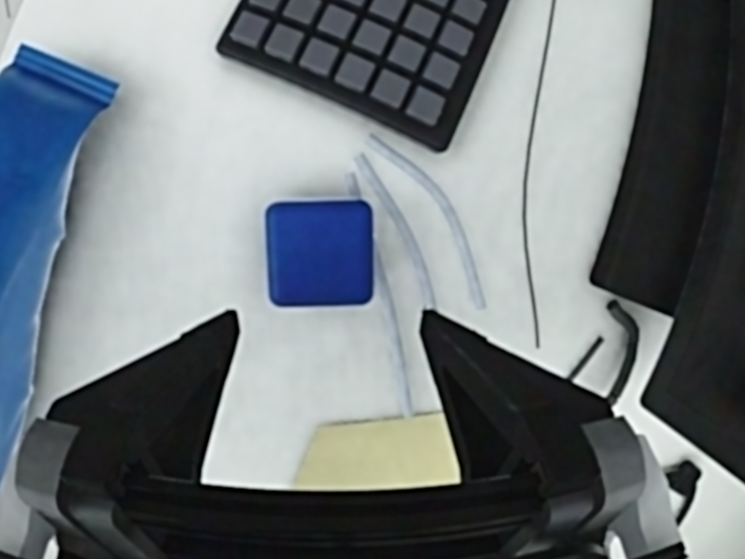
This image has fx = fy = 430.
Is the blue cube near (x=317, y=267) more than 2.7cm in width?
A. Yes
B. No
A

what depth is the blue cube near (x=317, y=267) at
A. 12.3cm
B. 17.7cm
B

